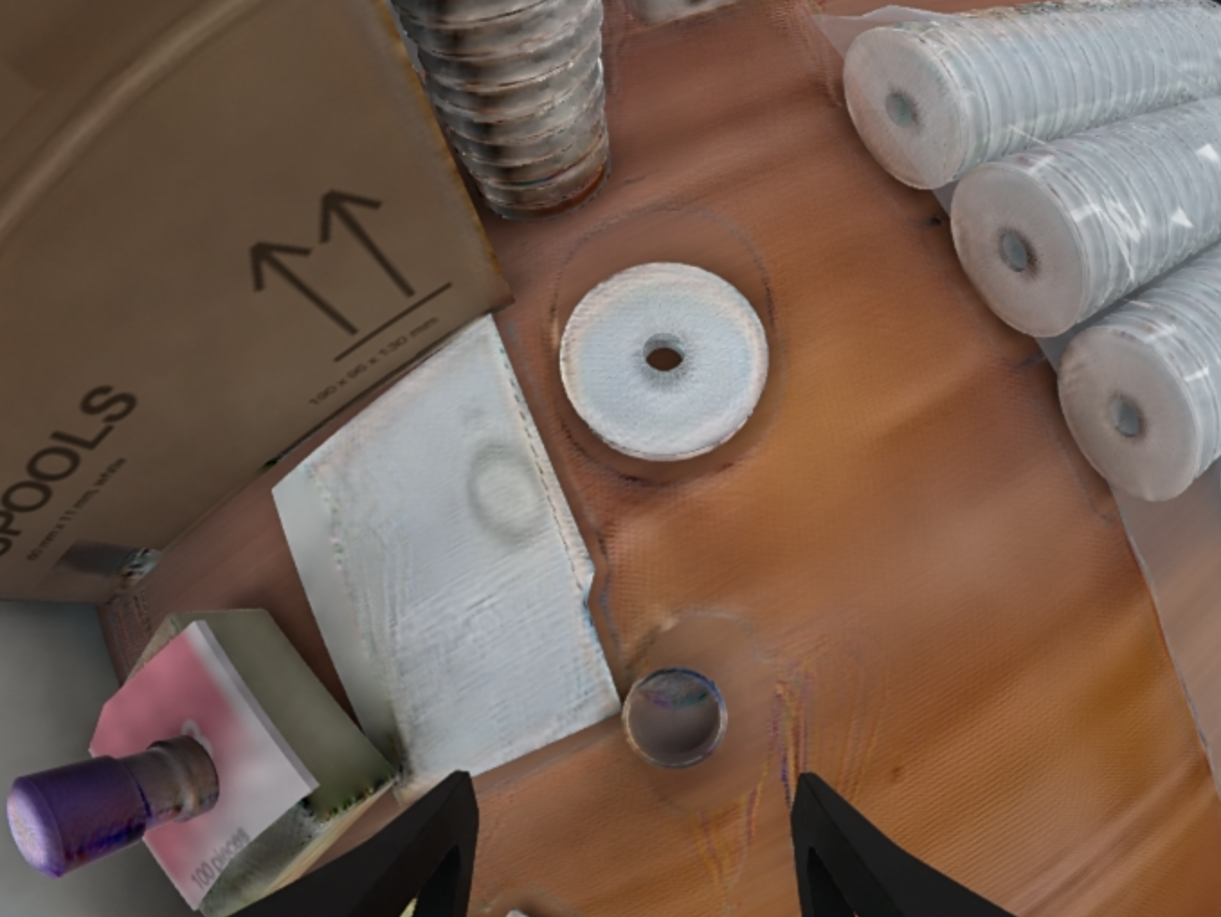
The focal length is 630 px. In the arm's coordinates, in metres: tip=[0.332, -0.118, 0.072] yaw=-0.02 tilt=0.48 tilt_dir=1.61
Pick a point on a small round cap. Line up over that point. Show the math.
Small round cap: at (660, 734)
Spot straight below the gripper: (643, 741)
Offset right in the image: about 0.005 m
Offset up in the image: about 0.002 m
Image right, in the arm's axes = (cos(yaw), sin(yaw)) = (cos(-0.02), sin(-0.02)) = (1.000, -0.020)
Image up, in the arm's axes = (-sin(yaw), cos(yaw)) = (0.020, 1.000)
Move = offset right * image right + offset up * image up = 0.005 * (1.000, -0.020) + 0.002 * (0.020, 1.000) = (0.005, 0.002) m
New position = tip + move = (0.332, -0.118) + (0.005, 0.002) = (0.337, -0.116) m
Length of the move = sqrt(0.005^2 + 0.002^2) = 0.005 m
Lined up to begin with (within 0.02 m)? 0.005 < 0.02, so yes
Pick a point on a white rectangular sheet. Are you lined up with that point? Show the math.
White rectangular sheet: at (424, 645)
Spot straight below the gripper: (643, 741)
Offset right in the image: about -0.063 m
Offset up in the image: about 0.026 m
Image right, in the arm's axes = (cos(yaw), sin(yaw)) = (cos(-0.02), sin(-0.02)) = (1.000, -0.020)
Image up, in the arm's axes = (-sin(yaw), cos(yaw)) = (0.020, 1.000)
Move = offset right * image right + offset up * image up = -0.063 * (1.000, -0.020) + 0.026 * (0.020, 1.000) = (-0.062, 0.027) m
New position = tip + move = (0.332, -0.118) + (-0.062, 0.027) = (0.270, -0.091) m
Length of the move = sqrt((-0.062)^2 + 0.027^2) = 0.068 m
Lined up (within 0.02 m)? 0.068 >= 0.02, so no
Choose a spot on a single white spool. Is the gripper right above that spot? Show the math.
Single white spool: at (696, 314)
Spot straight below the gripper: (643, 741)
Offset right in the image: about 0.016 m
Offset up in the image: about 0.116 m
Image right, in the arm's axes = (cos(yaw), sin(yaw)) = (cos(-0.02), sin(-0.02)) = (1.000, -0.020)
Image up, in the arm's axes = (-sin(yaw), cos(yaw)) = (0.020, 1.000)
Move = offset right * image right + offset up * image up = 0.016 * (1.000, -0.020) + 0.116 * (0.020, 1.000) = (0.018, 0.116) m
New position = tip + move = (0.332, -0.118) + (0.018, 0.116) = (0.350, -0.002) m
Length of the move = sqrt(0.018^2 + 0.116^2) = 0.117 m
Lined up (within 0.02 m)? 0.117 >= 0.02, so no
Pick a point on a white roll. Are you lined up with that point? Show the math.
White roll: at (991, 188)
Spot straight below the gripper: (643, 741)
Offset right in the image: about 0.100 m
Offset up in the image: about 0.151 m
Image right, in the arm's axes = (cos(yaw), sin(yaw)) = (cos(-0.02), sin(-0.02)) = (1.000, -0.020)
Image up, in the arm's axes = (-sin(yaw), cos(yaw)) = (0.020, 1.000)
Move = offset right * image right + offset up * image up = 0.100 * (1.000, -0.020) + 0.151 * (0.020, 1.000) = (0.103, 0.149) m
New position = tip + move = (0.332, -0.118) + (0.103, 0.149) = (0.435, 0.031) m
Length of the move = sqrt(0.103^2 + 0.149^2) = 0.181 m
Lined up (within 0.02 m)? 0.181 >= 0.02, so no
